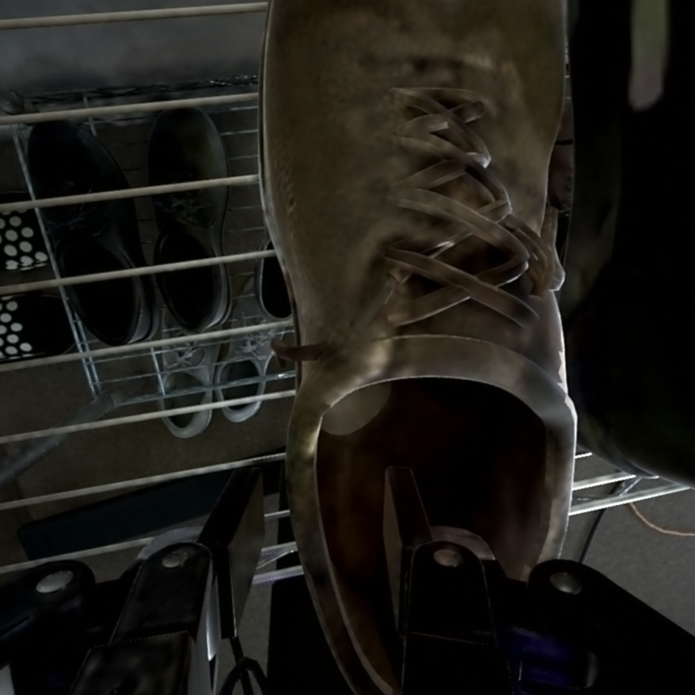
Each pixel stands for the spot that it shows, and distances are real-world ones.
The distance from pixel (616, 89) to pixel (284, 95) is 5.1 inches.
Along the camera's viewing axis, pixel (202, 295) is 22.0 inches out.
The estimated distance from pixel (162, 499) to pixel (227, 43) is 27.3 inches.
The z-distance from the camera to pixel (75, 219) is 18.0 inches.
